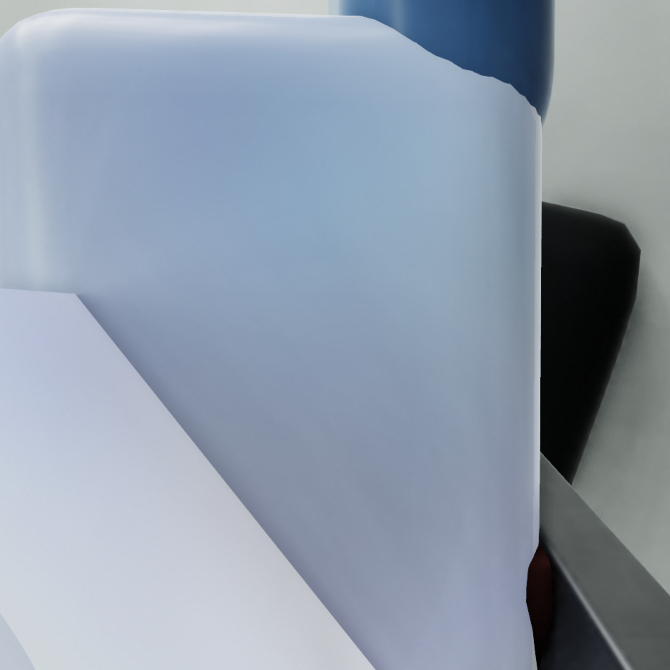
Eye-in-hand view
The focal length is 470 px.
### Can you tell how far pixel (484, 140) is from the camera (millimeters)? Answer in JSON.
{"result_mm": 33}

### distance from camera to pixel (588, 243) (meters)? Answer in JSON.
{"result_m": 0.134}

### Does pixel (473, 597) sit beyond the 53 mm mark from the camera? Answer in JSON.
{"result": false}

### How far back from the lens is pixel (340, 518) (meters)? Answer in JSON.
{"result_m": 0.033}

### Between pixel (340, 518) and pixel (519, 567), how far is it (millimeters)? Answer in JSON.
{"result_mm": 14}

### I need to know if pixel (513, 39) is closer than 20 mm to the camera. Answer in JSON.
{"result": false}

